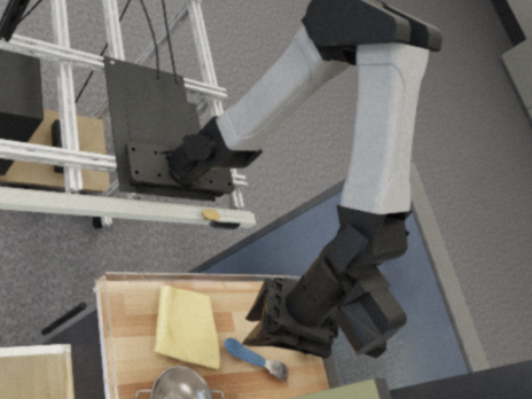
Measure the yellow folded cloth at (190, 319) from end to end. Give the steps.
Actual size ≈ 10.2 cm
Opposite edges: (186, 360), (193, 292)
Size in the image = sqrt((193 - 186)^2 + (360 - 292)^2) = 68 px
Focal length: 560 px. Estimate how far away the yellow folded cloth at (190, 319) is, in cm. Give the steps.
Depth = focal length * actual size / size in the image = 560 * 10.2 / 68 = 84.0 cm
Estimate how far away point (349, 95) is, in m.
2.578
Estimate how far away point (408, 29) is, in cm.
57.5
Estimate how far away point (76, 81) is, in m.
1.696
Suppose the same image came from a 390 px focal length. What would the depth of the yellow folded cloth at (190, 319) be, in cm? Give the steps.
Depth = focal length * actual size / size in the image = 390 * 10.2 / 68 = 58.5 cm
